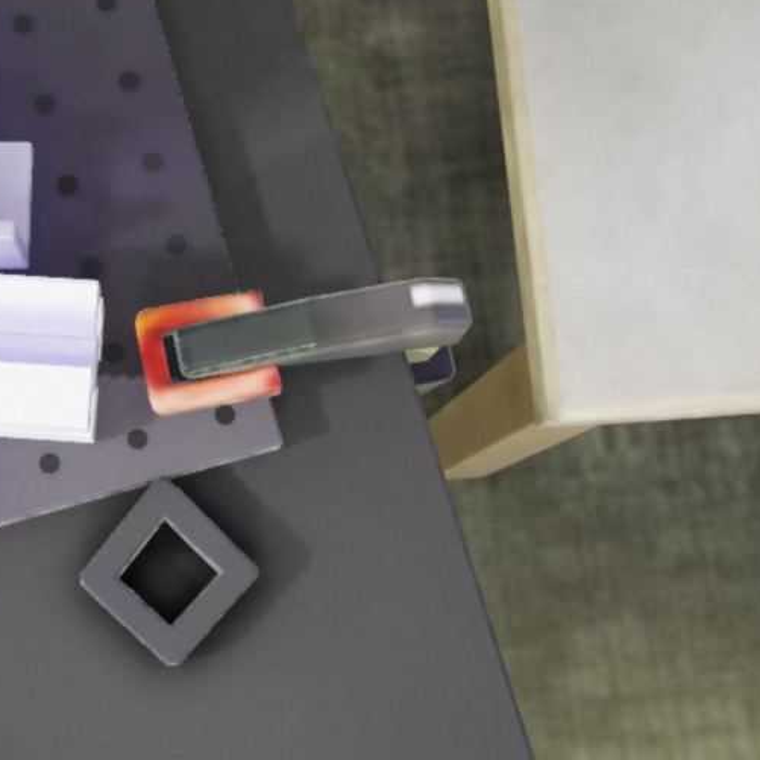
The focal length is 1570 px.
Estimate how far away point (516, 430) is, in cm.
85.5
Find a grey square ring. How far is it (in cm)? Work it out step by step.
Location: (231, 584)
Edge pixels: (118, 527), (218, 618)
Apparent size = √((218 − 118)² + (618 − 527)²) = 135 px
Real size ≈ 3.6 cm
Distance = focal length × real size / apparent size = 1570 × 3.6 / 135 = 41.9 cm
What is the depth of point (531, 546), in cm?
117.4
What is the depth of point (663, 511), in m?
1.176
